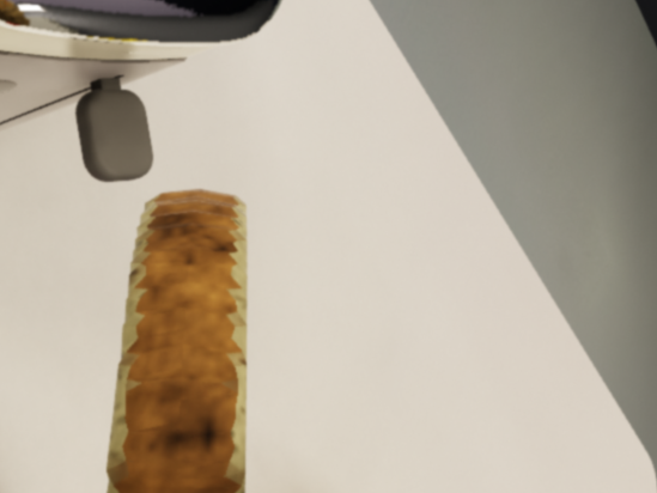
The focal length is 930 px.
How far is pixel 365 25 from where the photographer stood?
0.627 meters

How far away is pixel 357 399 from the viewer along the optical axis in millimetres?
567

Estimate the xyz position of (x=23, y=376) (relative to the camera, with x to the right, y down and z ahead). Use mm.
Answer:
(-130, 55, 391)

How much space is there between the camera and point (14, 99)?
0.284 metres

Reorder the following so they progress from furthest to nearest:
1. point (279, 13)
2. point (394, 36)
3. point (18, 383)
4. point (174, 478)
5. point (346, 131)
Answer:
point (394, 36) > point (346, 131) > point (279, 13) > point (18, 383) > point (174, 478)

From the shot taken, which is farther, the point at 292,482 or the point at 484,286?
the point at 484,286

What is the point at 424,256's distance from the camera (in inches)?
25.39

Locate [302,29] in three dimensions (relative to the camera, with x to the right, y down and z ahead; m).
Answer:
(-0.016, -0.135, 0.572)

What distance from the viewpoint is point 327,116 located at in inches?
22.84

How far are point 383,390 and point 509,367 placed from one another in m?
0.163

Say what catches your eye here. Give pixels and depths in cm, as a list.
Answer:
- bread slice [159,388]: 14.0 cm

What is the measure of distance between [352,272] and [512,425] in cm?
21.2

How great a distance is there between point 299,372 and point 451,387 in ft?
0.523

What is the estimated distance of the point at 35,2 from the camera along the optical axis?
0.210 metres

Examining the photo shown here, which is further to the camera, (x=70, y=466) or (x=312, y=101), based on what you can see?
(x=312, y=101)

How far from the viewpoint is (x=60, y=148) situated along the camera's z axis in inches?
16.51

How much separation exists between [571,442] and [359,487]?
0.285 m

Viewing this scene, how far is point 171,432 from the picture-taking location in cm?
13.8
